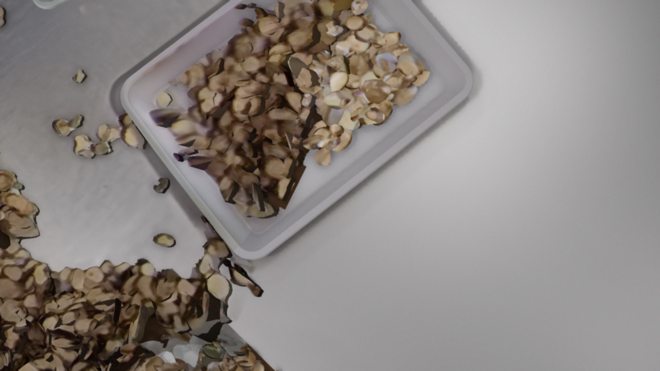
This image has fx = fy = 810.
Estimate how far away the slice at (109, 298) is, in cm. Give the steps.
True span ≈ 2.3 cm
Edges: (97, 300), (123, 296)
Span in pixels = sqrt((123 - 97)^2 + (300 - 296)^2) = 26 px
Depth = focal length * true span / span in pixels = 810 * 2.3 / 26 = 71.7 cm
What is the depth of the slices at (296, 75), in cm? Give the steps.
True span ≈ 21.8 cm
Edges: (192, 166), (369, 13)
Span in pixels = sqrt((369 - 192)^2 + (166 - 13)^2) = 234 px
Depth = focal length * true span / span in pixels = 810 * 21.8 / 234 = 75.5 cm
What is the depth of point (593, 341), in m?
0.71
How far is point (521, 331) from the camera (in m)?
0.72
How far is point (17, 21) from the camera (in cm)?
79.5
